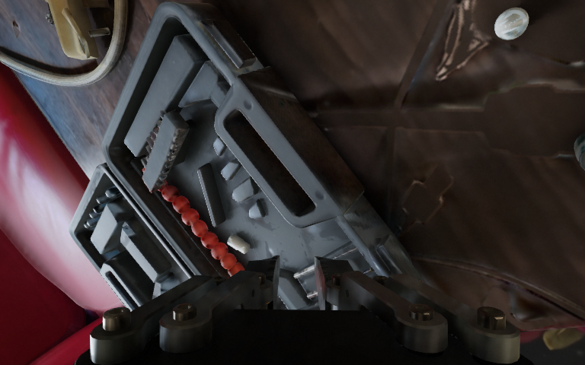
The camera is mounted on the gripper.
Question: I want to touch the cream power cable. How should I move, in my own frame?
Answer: left by 202mm / up by 127mm / forward by 130mm

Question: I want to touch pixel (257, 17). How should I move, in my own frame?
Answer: left by 22mm / up by 136mm / forward by 14mm

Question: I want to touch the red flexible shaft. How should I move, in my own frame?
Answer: left by 106mm / up by 29mm / forward by 102mm

